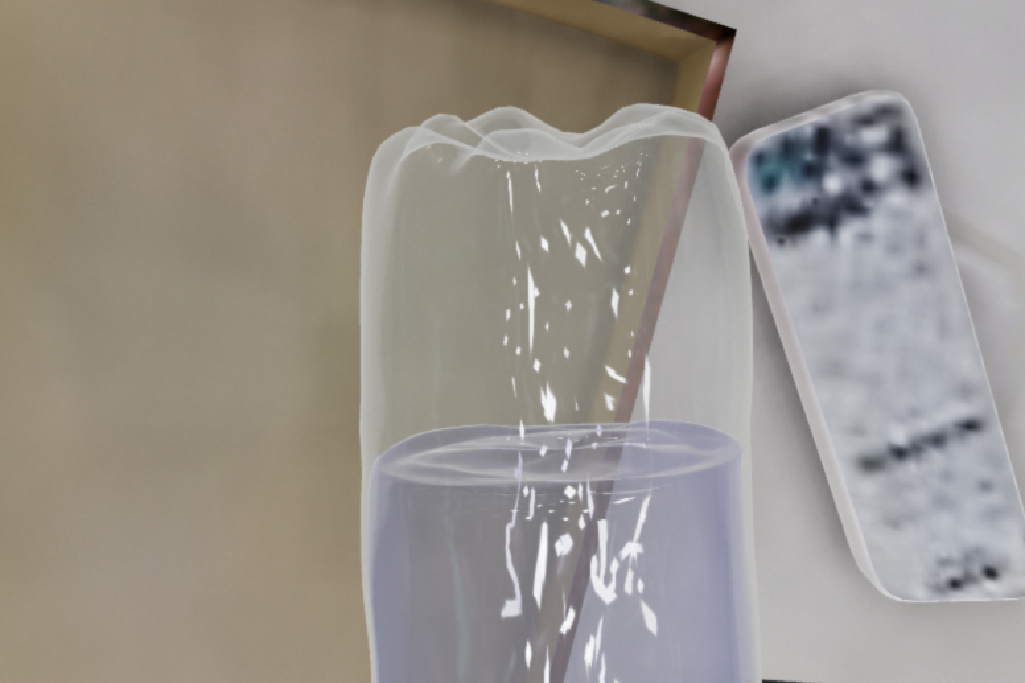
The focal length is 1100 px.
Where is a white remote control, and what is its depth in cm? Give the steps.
Location: (905, 301)
Endpoints: (813, 109), (948, 600)
Span in pixels = sqrt((948 - 813)**2 + (600 - 109)**2) = 509 px
True span ~ 13.9 cm
Depth = focal length * true span / span in pixels = 1100 * 13.9 / 509 = 30.0 cm
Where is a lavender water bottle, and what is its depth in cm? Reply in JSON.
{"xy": [576, 374], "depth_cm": 14.1}
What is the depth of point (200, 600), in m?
0.309
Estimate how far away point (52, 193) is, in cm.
28.7
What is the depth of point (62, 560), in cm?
30.4
